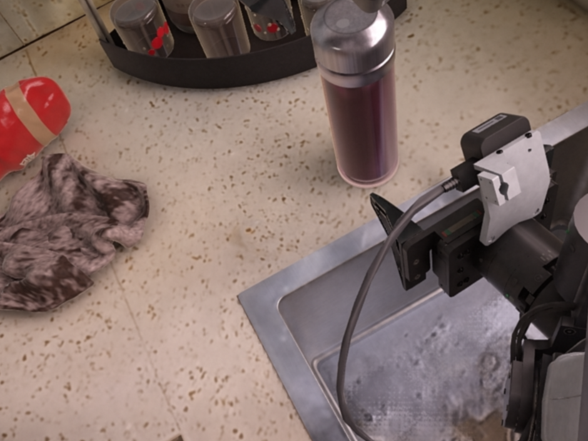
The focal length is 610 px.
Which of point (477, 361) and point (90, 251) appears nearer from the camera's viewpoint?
point (90, 251)

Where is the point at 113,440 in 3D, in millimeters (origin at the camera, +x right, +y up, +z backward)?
(-153, -187, -515)

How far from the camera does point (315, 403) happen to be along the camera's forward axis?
1.640 feet

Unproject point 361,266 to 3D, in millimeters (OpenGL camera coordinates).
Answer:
(64, -44, -582)

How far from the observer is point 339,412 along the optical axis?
66.8 centimetres

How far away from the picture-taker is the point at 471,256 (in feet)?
1.50

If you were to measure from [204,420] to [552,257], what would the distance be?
0.991ft

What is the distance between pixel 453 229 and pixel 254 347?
20.4 centimetres

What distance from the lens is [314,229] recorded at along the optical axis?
584 millimetres

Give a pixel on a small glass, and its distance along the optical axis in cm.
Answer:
(146, 24), 67.1 cm

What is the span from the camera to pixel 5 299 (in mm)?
572

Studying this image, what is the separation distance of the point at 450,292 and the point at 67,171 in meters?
0.40

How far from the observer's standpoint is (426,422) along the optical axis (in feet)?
2.13

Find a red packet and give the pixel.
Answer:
(17, 117)

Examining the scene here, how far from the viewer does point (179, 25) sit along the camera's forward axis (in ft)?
2.38

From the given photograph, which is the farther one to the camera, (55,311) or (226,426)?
(55,311)

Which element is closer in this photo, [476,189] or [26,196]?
[476,189]

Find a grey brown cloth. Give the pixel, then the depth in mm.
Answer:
(15,266), 584 mm

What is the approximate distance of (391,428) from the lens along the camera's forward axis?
65.1cm

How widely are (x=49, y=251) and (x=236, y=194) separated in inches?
7.46
